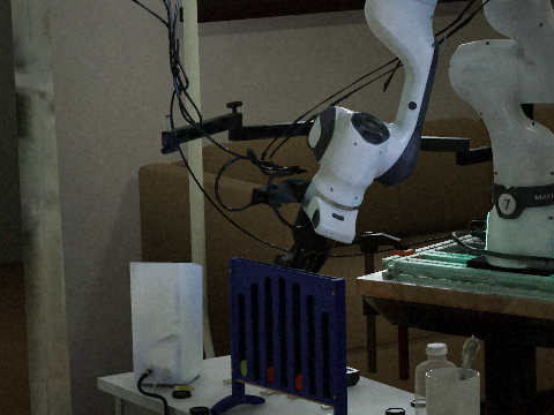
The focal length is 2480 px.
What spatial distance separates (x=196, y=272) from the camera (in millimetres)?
4111

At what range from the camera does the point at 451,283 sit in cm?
433.0

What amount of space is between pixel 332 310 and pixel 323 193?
0.302 metres

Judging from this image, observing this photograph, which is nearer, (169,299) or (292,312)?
(292,312)

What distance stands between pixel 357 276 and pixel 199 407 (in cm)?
209.3

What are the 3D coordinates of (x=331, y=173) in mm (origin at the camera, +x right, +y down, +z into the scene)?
(88, -54, 3957)

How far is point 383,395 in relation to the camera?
13.172 ft

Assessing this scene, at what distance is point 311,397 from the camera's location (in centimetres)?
379.7

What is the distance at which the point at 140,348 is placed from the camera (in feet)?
13.447

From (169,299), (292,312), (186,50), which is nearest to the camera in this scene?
(292,312)

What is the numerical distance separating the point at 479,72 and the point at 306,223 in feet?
1.482

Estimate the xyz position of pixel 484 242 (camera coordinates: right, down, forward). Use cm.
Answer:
(38.0, 6.5, 454.5)

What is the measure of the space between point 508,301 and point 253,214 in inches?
64.59

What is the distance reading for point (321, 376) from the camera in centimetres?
377.1

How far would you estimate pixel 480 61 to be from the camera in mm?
4229

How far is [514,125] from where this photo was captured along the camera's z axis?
423.2cm

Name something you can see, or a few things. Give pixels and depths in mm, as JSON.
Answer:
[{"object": "clear plastic bottle", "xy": [433, 386], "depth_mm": 3471}, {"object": "white router", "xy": [181, 341], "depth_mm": 4080}, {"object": "metal spoon", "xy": [469, 351], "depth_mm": 3662}, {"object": "blue token holder", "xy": [263, 323], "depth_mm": 3868}]
